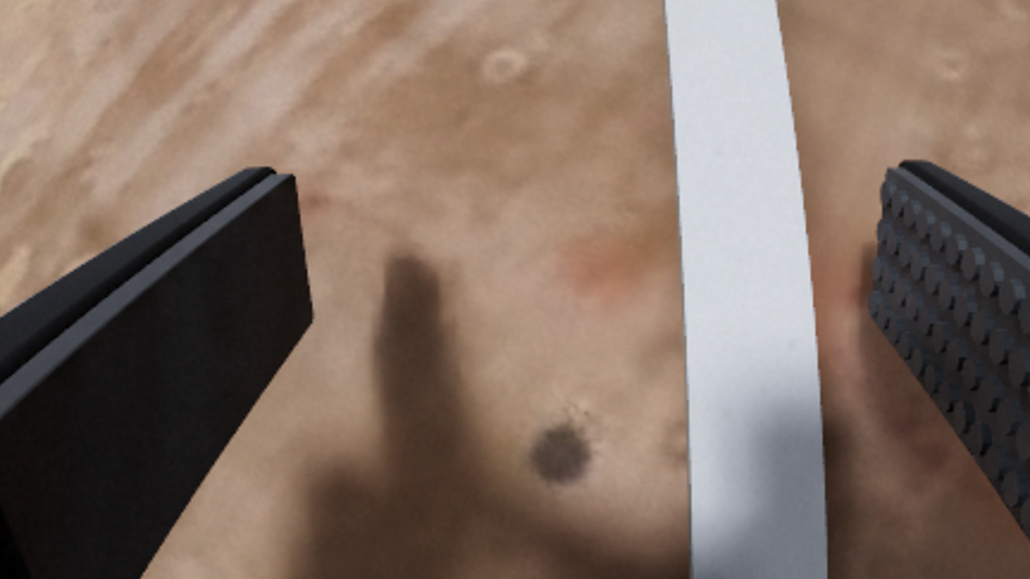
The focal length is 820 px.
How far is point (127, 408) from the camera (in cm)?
5.7
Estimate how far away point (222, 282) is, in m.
0.076
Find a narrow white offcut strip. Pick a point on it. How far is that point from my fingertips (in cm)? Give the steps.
Where the fingertips would meet: at (588, 215), depth ≈ 11.0 cm
Narrow white offcut strip: at (752, 158), depth ≈ 13.5 cm
Ahead = object depth − fingertip depth = 13.5 − 11.0 = 2.5 cm
Right of the fingertips ≈ 2.9 cm
Down from the fingertips ≈ -1.3 cm
Straight-line distance = √(ahead² + right² + down²) = √(2.5² + 2.9² + (-1.3)²) = 4.0 cm
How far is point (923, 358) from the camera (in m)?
0.082
